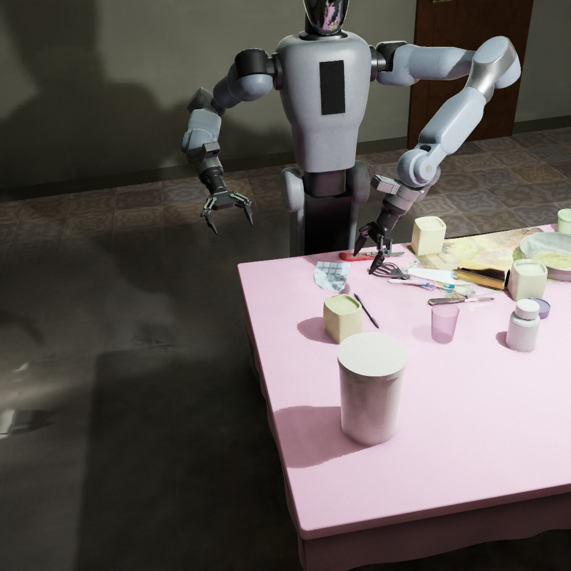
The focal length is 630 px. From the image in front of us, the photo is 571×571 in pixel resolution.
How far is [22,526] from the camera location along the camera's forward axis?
6.516ft

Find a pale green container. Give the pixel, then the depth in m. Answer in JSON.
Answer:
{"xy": [341, 320], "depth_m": 1.530}

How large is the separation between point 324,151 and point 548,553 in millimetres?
1353

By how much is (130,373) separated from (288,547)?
3.427ft

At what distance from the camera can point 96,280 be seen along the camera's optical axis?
3.229 m

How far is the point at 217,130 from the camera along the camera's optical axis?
1.886 m

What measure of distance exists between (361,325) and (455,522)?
530mm

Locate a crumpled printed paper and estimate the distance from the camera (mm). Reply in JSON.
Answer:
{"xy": [333, 278], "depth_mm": 1829}

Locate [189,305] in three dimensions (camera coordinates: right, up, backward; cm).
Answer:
(-45.6, -9.4, -300.4)

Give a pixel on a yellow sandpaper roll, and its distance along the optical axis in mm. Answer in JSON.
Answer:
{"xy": [472, 270], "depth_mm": 1753}

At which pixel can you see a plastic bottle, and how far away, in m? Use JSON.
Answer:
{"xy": [519, 329], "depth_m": 1.490}

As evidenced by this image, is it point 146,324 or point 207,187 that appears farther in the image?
point 146,324

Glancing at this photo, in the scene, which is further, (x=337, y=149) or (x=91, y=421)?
(x=91, y=421)

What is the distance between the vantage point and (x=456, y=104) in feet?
5.211

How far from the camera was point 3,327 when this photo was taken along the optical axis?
290.5 centimetres

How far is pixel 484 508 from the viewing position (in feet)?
3.902

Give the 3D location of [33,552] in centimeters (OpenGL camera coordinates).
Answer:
(-76.4, -80.8, -190.7)

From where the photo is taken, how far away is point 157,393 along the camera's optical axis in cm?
248.8

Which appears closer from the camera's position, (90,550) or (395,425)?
(395,425)

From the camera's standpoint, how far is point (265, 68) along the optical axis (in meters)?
1.783

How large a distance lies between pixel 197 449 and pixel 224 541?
0.393 meters
